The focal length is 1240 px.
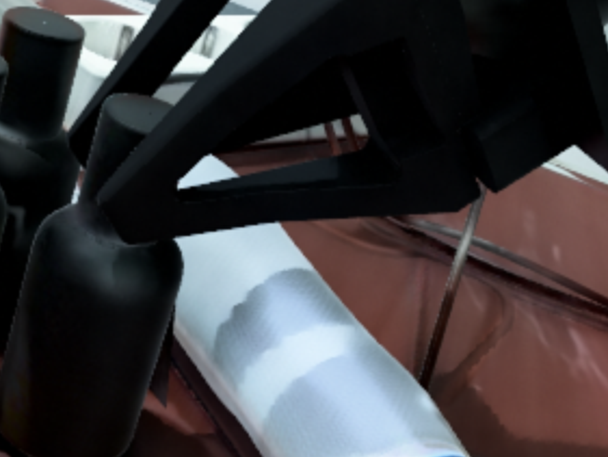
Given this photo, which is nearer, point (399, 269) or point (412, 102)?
point (412, 102)

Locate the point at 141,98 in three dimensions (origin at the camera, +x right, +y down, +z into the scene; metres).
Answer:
(-0.036, -0.029, 0.274)

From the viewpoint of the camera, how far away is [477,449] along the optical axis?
361mm

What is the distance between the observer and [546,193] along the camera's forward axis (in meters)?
0.561

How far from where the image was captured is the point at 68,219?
276 mm

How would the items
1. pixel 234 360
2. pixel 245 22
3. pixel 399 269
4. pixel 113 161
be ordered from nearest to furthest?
pixel 113 161 → pixel 234 360 → pixel 399 269 → pixel 245 22

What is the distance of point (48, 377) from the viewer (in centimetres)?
27.9

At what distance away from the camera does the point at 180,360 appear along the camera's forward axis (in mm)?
351

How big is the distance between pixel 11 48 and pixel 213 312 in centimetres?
8.5

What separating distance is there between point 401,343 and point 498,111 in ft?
0.499

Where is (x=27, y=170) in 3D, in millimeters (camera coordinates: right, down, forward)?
(-69, -14, 304)

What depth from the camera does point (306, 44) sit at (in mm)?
243

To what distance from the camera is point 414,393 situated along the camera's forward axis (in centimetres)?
29.6

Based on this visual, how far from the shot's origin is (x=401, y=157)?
26.4 centimetres

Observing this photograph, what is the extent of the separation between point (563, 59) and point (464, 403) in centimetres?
15.6

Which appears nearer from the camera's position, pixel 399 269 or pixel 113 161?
pixel 113 161

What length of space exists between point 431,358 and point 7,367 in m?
0.135
